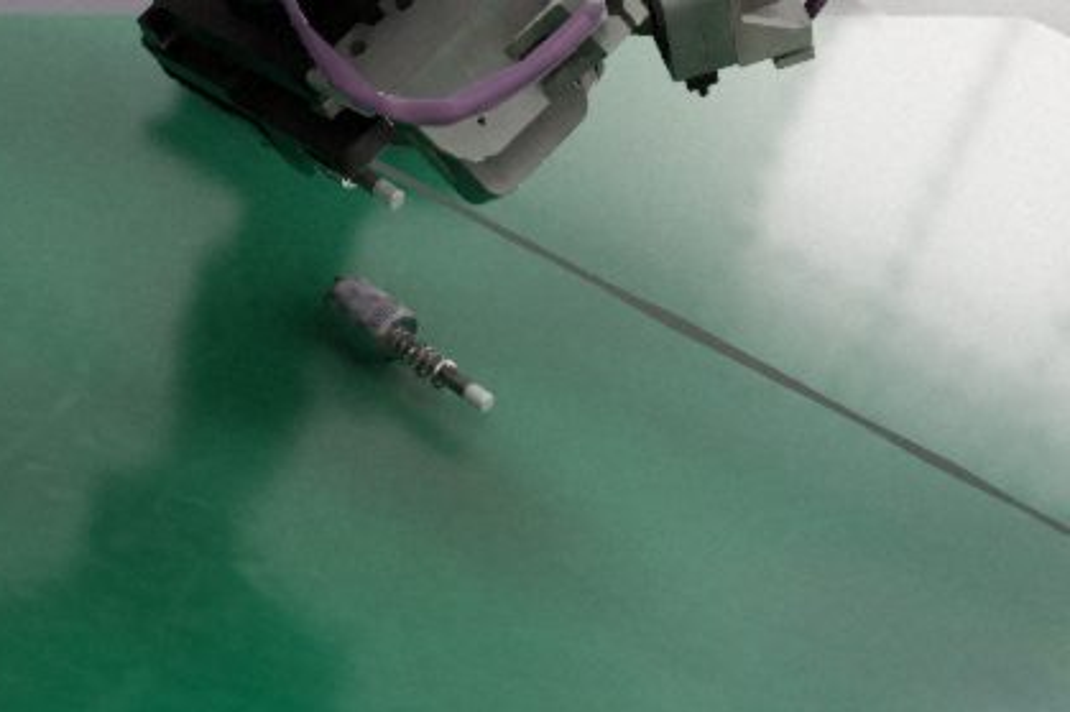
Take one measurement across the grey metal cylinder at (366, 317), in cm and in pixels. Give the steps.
Real size ≈ 3.3 cm
Edge pixels: (329, 290), (395, 338)
Size in the image = √((395 − 329)² + (338 − 290)²) = 82 px
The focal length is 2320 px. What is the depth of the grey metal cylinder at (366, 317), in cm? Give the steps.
Distance = focal length × real size ÷ size in the image = 2320 × 3.3 ÷ 82 = 93.4 cm
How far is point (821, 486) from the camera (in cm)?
96.5
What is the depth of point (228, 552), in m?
0.695
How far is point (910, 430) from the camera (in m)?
1.092
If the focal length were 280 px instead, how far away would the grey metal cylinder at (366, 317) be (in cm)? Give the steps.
Distance = focal length × real size ÷ size in the image = 280 × 3.3 ÷ 82 = 11.3 cm
